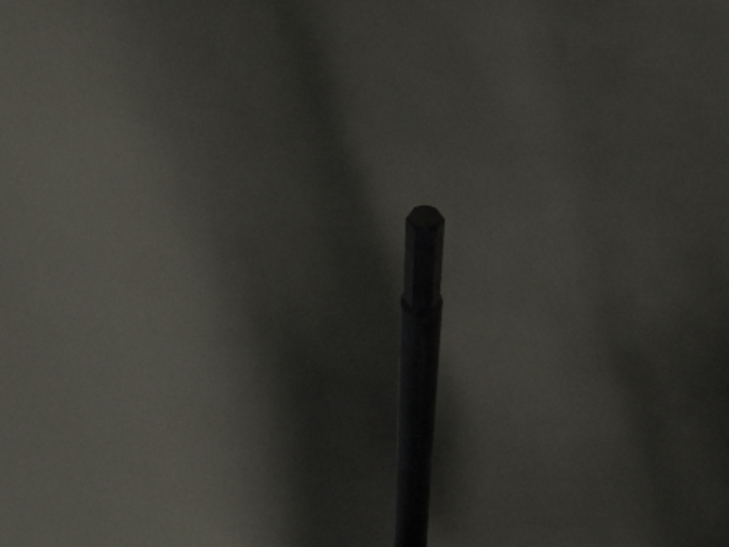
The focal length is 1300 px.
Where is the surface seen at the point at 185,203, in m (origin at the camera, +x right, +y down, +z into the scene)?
(-0.032, -0.012, 0.232)

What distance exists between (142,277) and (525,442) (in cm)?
8.5

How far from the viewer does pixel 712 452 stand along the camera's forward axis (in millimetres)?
256

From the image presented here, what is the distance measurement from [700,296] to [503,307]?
1.37 inches

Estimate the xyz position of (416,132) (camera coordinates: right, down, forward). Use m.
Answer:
(0.008, -0.022, 0.207)

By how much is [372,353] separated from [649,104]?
0.277 feet

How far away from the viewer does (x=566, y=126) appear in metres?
0.199

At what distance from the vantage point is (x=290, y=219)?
22.9 cm

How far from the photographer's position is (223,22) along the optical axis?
19.8 cm

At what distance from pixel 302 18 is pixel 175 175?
0.045 meters

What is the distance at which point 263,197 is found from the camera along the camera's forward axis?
0.226 metres

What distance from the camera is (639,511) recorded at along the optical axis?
27.8 centimetres

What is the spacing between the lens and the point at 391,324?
0.246 metres

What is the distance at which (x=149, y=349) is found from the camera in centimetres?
27.0

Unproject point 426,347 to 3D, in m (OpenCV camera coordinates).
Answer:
(0.005, 0.006, 0.110)

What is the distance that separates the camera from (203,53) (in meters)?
0.203

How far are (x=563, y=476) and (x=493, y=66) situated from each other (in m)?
0.111
